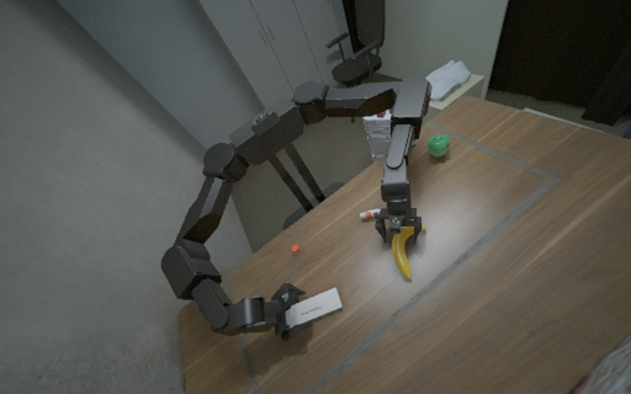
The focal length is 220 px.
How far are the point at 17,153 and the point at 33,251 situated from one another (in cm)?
38.8

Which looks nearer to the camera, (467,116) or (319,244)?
(319,244)

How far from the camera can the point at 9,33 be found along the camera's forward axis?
1.04 metres

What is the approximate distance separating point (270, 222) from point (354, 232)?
4.868ft

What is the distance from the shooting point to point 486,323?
1.666 feet

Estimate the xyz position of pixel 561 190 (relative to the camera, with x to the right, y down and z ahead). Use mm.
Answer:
(682, -19, 605)

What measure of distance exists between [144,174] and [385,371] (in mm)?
1497

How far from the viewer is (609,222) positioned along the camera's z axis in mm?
529

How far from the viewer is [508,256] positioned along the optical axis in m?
0.56

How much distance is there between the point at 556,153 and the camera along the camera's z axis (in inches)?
26.24

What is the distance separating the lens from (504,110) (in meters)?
0.82

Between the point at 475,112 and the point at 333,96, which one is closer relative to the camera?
the point at 333,96

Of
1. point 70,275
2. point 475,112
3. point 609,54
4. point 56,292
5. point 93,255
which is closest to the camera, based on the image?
point 56,292

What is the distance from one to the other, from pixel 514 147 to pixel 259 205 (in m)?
2.06

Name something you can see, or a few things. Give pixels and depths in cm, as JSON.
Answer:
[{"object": "yellow toy banana", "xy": [401, 253], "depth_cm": 63.6}]

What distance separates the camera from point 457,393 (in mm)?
462

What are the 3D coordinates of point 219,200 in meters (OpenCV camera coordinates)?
(-0.328, 0.011, 0.750)

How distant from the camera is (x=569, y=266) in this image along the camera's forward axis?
51.0 cm
